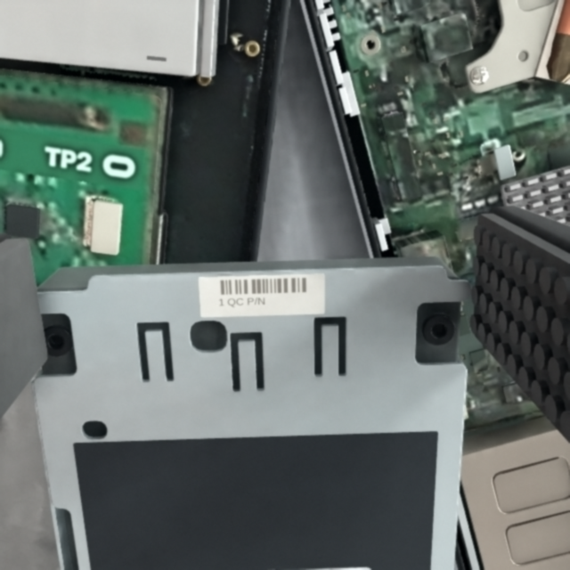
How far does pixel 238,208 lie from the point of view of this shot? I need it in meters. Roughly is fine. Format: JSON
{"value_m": 0.16}

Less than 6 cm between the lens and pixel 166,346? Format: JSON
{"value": false}

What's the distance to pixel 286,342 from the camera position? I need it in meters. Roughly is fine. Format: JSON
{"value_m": 0.11}

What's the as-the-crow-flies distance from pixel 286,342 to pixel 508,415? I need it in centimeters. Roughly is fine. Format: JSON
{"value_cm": 14}

